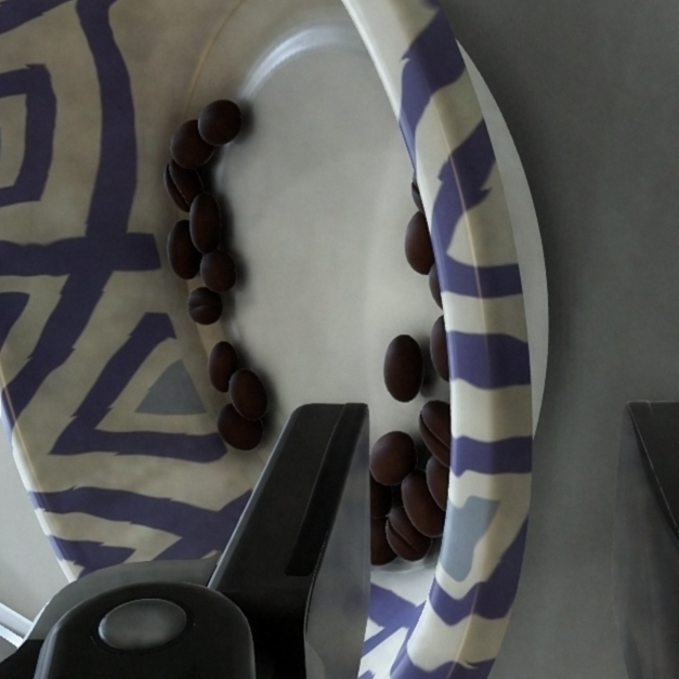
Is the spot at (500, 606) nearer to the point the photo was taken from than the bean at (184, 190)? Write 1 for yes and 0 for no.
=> 1
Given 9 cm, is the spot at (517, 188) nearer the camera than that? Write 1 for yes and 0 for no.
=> 0
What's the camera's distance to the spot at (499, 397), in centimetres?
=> 12.9 cm
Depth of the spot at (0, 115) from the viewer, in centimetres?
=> 22.6 cm
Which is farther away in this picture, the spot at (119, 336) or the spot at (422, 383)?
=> The spot at (119, 336)
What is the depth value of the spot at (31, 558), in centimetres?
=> 35.6 cm
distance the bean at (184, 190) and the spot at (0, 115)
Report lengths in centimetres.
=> 3.5 cm
